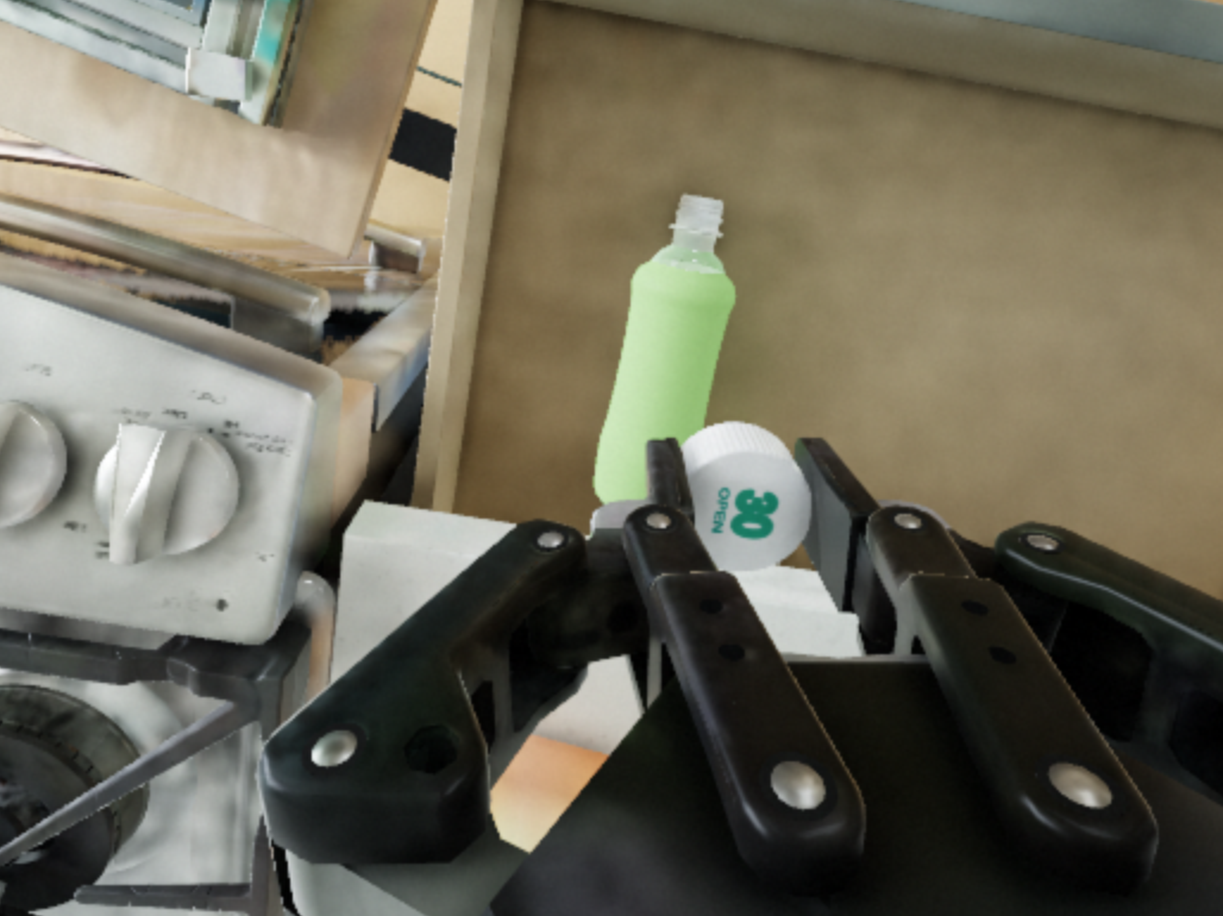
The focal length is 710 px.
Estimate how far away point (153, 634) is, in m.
0.37
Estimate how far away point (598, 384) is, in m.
0.50
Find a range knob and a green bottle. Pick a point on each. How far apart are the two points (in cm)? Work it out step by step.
Range knob: at (8, 462), depth ≈ 28.3 cm
Green bottle: at (643, 398), depth ≈ 43.8 cm
Difference across the image ≈ 26.8 cm
Depth difference = 43.8 - 28.3 = 15.5 cm
Distance = sqrt(difference across the image^2 + depth difference^2) = sqrt(26.8^2 + 15.5^2) = 31.0 cm
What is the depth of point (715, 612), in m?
0.09
